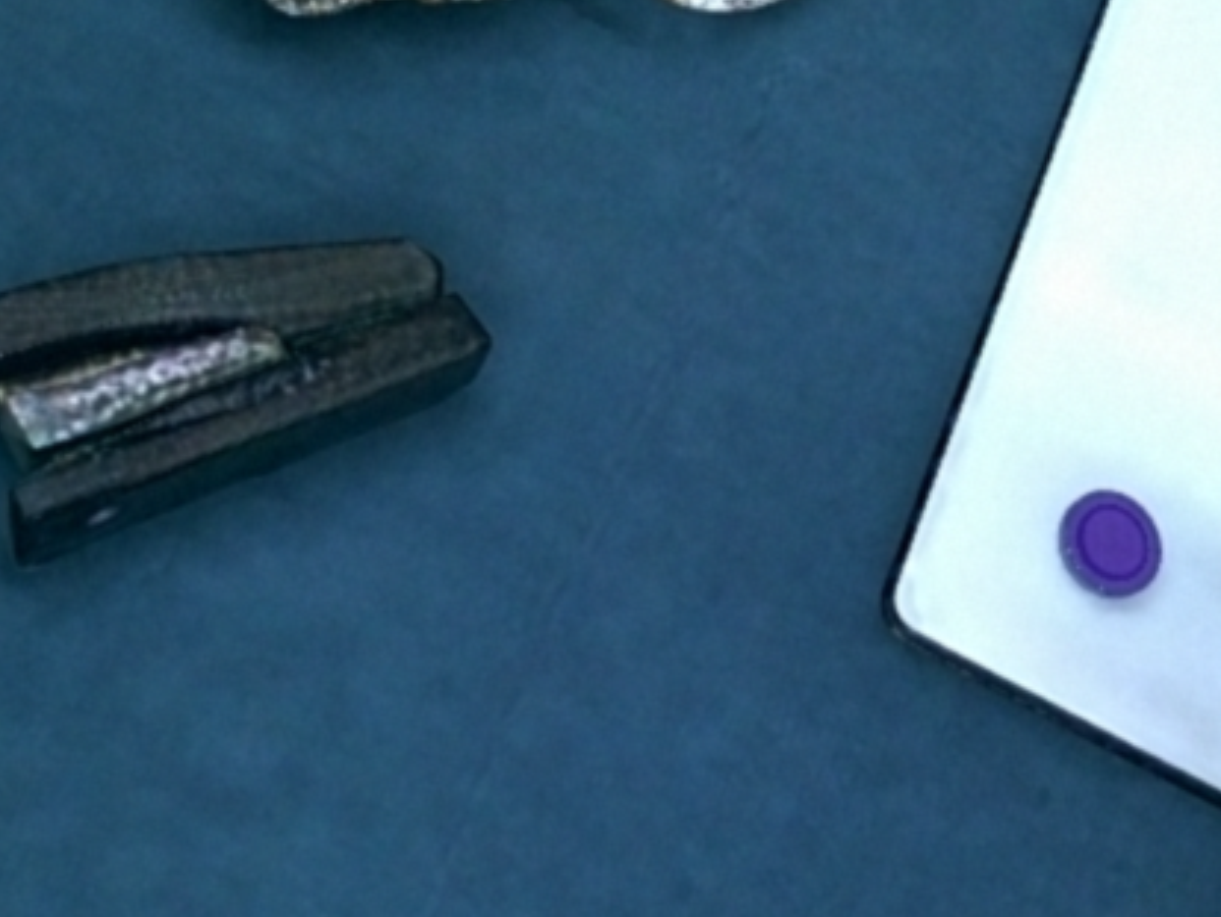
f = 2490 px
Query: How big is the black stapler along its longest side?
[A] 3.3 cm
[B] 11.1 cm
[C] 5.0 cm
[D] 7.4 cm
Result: B
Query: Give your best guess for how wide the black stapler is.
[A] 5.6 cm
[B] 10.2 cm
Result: A
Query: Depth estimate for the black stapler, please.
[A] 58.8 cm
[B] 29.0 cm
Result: A
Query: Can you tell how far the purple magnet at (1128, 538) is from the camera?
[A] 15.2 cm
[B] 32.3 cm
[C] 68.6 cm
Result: C
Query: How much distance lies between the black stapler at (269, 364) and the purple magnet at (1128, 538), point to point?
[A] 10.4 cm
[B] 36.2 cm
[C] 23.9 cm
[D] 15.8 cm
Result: C
